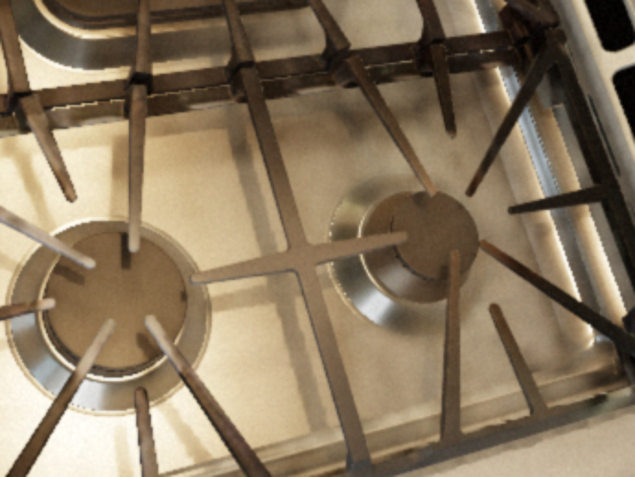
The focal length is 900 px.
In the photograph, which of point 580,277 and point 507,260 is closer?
point 507,260

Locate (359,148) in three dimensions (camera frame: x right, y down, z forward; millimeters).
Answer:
(33, -70, 706)

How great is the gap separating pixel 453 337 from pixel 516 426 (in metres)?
0.069

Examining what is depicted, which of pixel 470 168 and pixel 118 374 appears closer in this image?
pixel 118 374

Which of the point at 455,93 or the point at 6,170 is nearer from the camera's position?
the point at 6,170

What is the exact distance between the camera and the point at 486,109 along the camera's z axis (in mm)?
755

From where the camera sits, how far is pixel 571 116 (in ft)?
2.266

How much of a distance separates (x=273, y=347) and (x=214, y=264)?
72 mm

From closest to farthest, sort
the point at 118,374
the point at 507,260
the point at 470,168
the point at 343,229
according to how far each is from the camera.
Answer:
the point at 118,374 → the point at 507,260 → the point at 343,229 → the point at 470,168

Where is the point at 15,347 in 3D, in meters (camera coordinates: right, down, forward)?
(-0.197, 0.071, 0.578)

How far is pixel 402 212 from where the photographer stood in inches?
25.52

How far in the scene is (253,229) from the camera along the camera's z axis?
25.86 inches

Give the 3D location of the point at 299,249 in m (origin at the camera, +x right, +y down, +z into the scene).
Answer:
(-0.012, 0.007, 0.580)

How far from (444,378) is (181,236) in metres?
0.206

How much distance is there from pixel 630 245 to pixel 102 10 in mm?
414

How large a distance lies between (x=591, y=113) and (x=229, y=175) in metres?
0.290

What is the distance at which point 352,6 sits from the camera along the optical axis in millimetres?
745

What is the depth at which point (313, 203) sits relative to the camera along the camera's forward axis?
0.679m

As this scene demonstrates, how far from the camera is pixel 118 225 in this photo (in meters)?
0.621

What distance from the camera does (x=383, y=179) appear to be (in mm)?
700

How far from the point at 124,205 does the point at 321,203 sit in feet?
0.484

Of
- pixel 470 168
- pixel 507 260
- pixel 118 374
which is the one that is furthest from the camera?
pixel 470 168

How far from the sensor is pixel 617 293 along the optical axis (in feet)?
2.281
